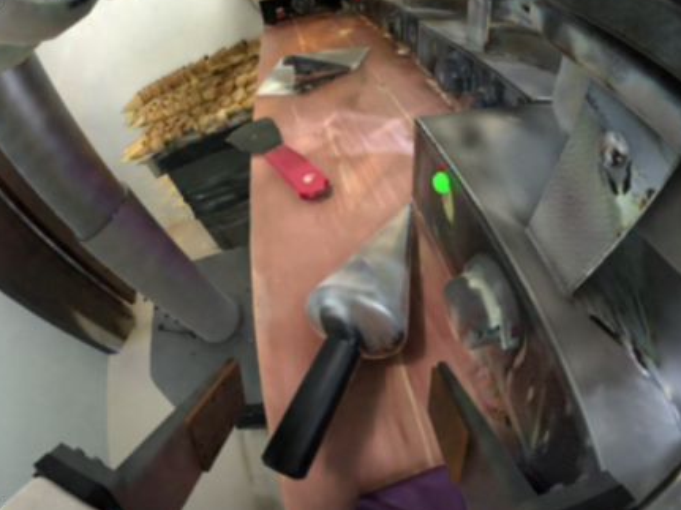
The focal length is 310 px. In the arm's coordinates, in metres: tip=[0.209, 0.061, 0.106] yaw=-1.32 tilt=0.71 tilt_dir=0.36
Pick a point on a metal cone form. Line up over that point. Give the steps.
Metal cone form: pixel (361, 303)
Where the gripper would land: (352, 404)
Gap right in the picture ≈ 0.011 m
Gap up in the picture ≈ 0.047 m
Picture right, in the arm's axes = (cos(yaw), sin(yaw)) = (cos(-1.32), sin(-1.32)) = (0.248, -0.969)
Picture up, in the arm's axes = (-sin(yaw), cos(yaw)) = (0.969, 0.248)
Move = gap right × picture right + gap up × picture up = 0.011 × (0.248, -0.969) + 0.047 × (0.969, 0.248) = (0.048, 0.001) m
New position = tip + move = (0.209, 0.061) + (0.048, 0.001) = (0.257, 0.062) m
Length of the move = √(0.048² + 0.001²) = 0.048 m
Lined up already (within 0.02 m)? 0.048 ≥ 0.02, so no
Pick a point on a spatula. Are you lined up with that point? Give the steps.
Spatula: pixel (252, 136)
Where the gripper would land: (352, 404)
Gap right in the picture ≈ -0.137 m
Gap up in the picture ≈ 0.308 m
Picture right, in the arm's axes = (cos(yaw), sin(yaw)) = (cos(-1.32), sin(-1.32)) = (0.248, -0.969)
Picture up, in the arm's axes = (-sin(yaw), cos(yaw)) = (0.969, 0.248)
Move = gap right × picture right + gap up × picture up = -0.137 × (0.248, -0.969) + 0.308 × (0.969, 0.248) = (0.264, 0.209) m
New position = tip + move = (0.209, 0.061) + (0.264, 0.209) = (0.473, 0.270) m
Length of the move = √(0.264² + 0.209²) = 0.337 m
Lined up (within 0.02 m)? 0.337 ≥ 0.02, so no
